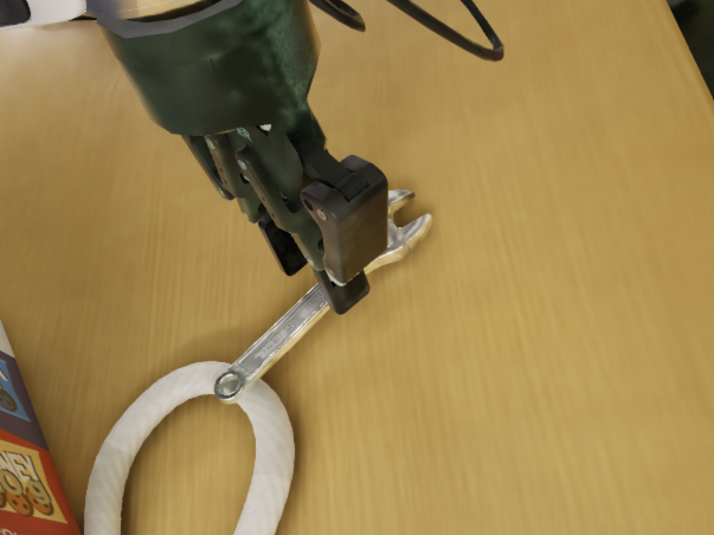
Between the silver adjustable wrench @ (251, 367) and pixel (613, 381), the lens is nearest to pixel (613, 381).
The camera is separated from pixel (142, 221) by 0.545m.
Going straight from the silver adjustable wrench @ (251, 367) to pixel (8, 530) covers 0.131m.
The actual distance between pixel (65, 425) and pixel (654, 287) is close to 0.327m.
